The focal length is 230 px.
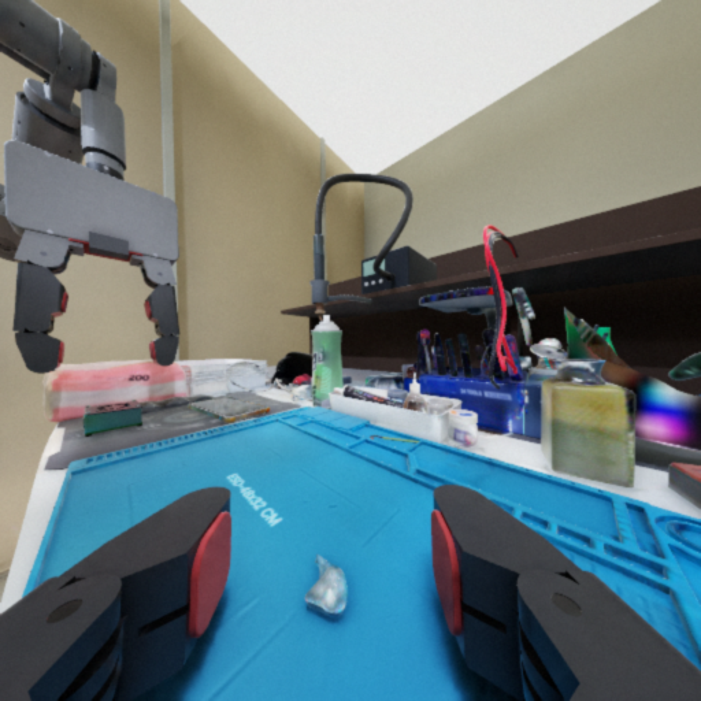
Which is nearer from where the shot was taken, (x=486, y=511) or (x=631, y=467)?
(x=486, y=511)

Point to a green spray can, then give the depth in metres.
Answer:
[330,378], 0.466 metres

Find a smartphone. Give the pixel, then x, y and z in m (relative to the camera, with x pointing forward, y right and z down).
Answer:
[234, 408], at (0.426, -0.216, 0.109)

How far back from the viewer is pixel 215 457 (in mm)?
260

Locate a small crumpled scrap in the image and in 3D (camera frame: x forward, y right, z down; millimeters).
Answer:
(323, 598), at (108, -13, 118)

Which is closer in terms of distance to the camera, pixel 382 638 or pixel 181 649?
pixel 181 649

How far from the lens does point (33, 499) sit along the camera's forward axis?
0.642 ft

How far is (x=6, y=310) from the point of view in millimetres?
873

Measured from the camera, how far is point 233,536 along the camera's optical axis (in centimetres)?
15.3

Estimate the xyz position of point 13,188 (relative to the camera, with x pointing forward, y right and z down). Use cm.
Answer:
(28.8, -42.6, -20.5)

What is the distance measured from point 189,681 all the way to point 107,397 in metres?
0.537

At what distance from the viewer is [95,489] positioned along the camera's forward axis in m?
0.204

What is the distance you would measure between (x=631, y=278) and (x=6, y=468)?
214.2 centimetres

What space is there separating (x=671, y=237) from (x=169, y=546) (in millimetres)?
708

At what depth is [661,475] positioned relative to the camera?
0.222m

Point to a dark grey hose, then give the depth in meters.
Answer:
[325,185], 0.608 meters

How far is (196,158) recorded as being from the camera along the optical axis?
1.365 m

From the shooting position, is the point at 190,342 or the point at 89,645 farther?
the point at 190,342

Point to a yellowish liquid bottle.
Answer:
(594,434)

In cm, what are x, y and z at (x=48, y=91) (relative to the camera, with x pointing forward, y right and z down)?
(34.4, -45.5, -39.1)

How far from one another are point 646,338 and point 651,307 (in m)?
0.082

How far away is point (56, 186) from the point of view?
314mm
